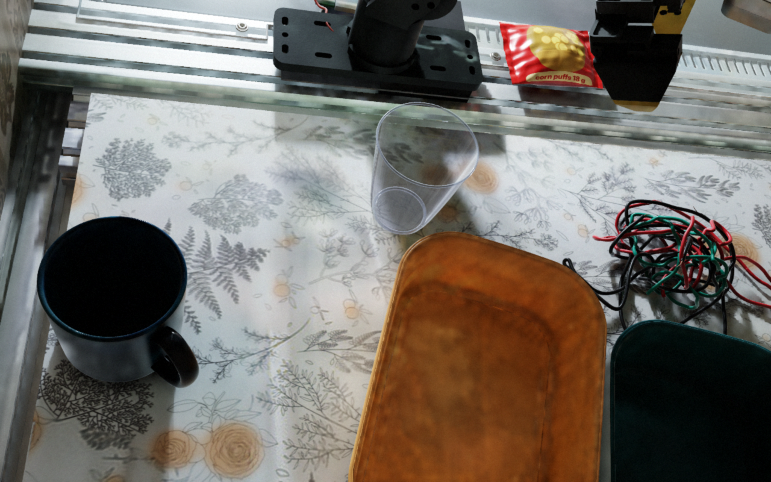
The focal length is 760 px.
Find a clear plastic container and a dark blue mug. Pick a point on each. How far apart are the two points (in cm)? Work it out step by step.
Clear plastic container: pixel (418, 162), depth ≈ 65.5 cm
Dark blue mug: pixel (91, 281), depth ≈ 55.3 cm
Gap in the image plane ≈ 25.9 cm
Depth gap = 65.5 − 55.3 = 10.2 cm
Straight-line distance = √(gap in the image plane² + depth gap²) = √(25.9² + 10.2²) = 27.8 cm
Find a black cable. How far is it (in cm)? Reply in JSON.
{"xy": [651, 258], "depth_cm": 65.7}
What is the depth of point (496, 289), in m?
0.62
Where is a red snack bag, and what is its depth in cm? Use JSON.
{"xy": [530, 62], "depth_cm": 76.7}
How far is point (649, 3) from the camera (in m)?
0.55
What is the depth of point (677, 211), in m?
0.73
